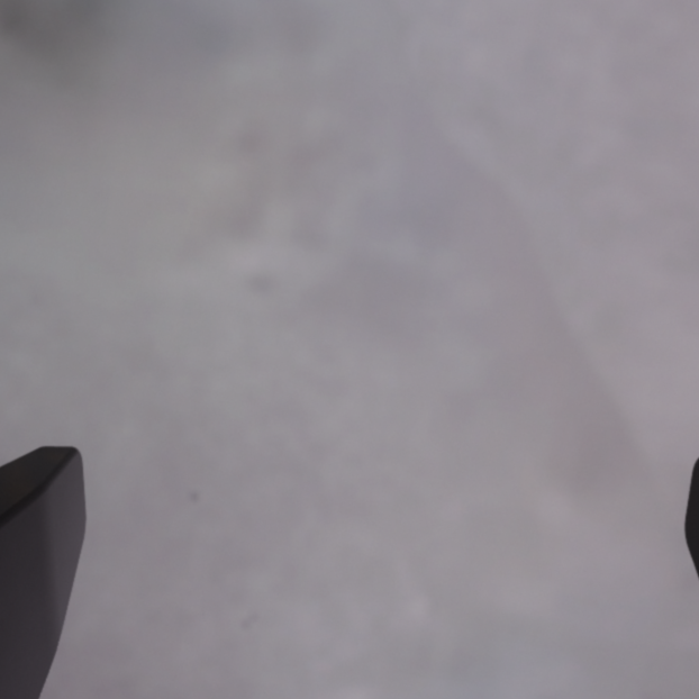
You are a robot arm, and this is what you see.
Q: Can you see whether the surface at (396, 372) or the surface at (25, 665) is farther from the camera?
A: The surface at (396, 372).
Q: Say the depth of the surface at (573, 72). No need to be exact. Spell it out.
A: Eighteen centimetres.
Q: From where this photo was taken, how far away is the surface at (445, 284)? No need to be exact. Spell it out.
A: Eighteen centimetres.
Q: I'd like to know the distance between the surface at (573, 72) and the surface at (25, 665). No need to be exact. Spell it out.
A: Fourteen centimetres.
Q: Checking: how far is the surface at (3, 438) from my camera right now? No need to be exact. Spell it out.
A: Nineteen centimetres.
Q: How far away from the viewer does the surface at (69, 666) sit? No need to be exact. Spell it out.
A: Twenty centimetres.
